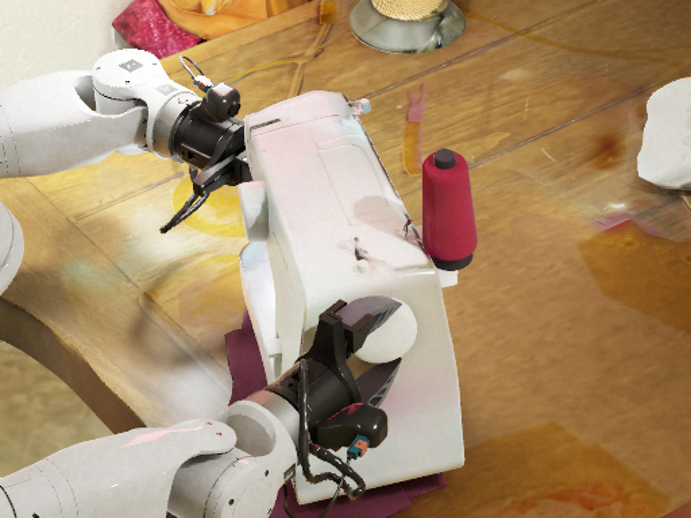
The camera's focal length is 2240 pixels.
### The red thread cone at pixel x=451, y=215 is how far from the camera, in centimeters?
204 cm

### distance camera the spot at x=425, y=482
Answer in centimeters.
226 cm

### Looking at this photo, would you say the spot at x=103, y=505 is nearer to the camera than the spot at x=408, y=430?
yes

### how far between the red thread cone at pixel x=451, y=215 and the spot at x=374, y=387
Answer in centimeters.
17 cm

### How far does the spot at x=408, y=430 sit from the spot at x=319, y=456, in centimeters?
25 cm

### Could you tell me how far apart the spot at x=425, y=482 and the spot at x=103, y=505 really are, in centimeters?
53 cm

